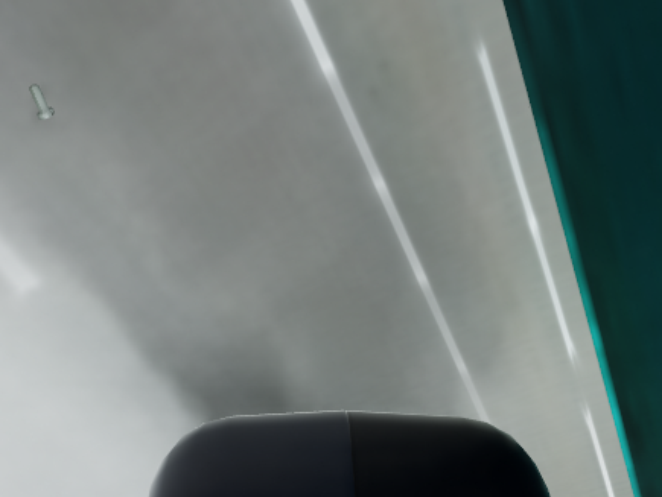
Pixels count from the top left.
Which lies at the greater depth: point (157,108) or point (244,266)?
Point (244,266).
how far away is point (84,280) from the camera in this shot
Roughly 136 millimeters.
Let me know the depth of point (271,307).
Roughly 143 millimeters.
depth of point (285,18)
Roughly 108 millimeters.
